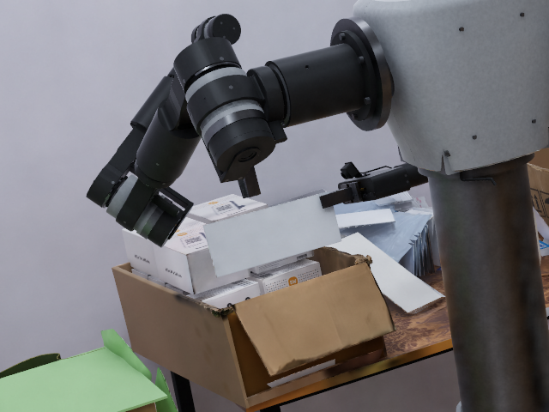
The distance from the brown carton seen at (x=348, y=320) to the surface at (x=293, y=100) is 0.63 m.
The brown carton seen at (x=348, y=320) is at a depth of 2.69 m.
The photo places the surface at (x=499, y=266) at a depth of 2.34 m.
For the surface at (x=172, y=364) versus the surface at (x=325, y=94), the deeper object is the surface at (x=172, y=364).
Of the two, the surface at (x=500, y=209) and the surface at (x=368, y=329), the one nearest the camera is the surface at (x=500, y=209).
